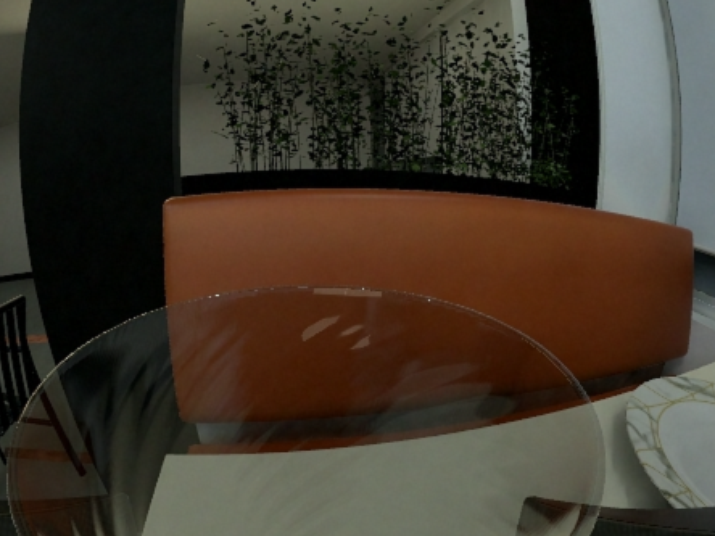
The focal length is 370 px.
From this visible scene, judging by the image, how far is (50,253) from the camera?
59.7cm

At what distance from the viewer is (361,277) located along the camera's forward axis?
0.616 metres

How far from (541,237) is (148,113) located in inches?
31.69

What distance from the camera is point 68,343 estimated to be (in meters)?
0.646

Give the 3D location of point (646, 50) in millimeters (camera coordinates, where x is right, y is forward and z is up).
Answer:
(960, 819, 755)

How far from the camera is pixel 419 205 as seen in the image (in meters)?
0.639

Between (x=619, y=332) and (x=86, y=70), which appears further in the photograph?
(x=619, y=332)

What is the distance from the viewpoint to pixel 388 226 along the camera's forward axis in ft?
2.053

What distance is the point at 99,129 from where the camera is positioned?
1.868 feet

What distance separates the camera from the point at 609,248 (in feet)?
2.390

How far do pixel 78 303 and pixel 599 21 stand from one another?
1565 mm

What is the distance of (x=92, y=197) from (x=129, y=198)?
87 millimetres

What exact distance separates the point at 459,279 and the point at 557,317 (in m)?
0.259

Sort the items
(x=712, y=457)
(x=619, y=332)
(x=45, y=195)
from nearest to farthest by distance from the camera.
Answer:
1. (x=712, y=457)
2. (x=45, y=195)
3. (x=619, y=332)

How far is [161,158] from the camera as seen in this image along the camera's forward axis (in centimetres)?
61.4

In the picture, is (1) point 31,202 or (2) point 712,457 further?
(1) point 31,202

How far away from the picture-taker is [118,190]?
60.8 cm

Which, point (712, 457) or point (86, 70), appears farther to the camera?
point (86, 70)

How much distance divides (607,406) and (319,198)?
0.507m

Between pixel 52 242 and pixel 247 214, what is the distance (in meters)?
0.463

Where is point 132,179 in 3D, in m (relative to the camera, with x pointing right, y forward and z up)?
(-0.428, 0.610, 0.184)

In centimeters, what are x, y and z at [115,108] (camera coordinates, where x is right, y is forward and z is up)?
(-46.1, 56.8, 32.9)

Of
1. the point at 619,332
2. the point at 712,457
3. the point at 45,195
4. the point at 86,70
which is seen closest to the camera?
the point at 712,457
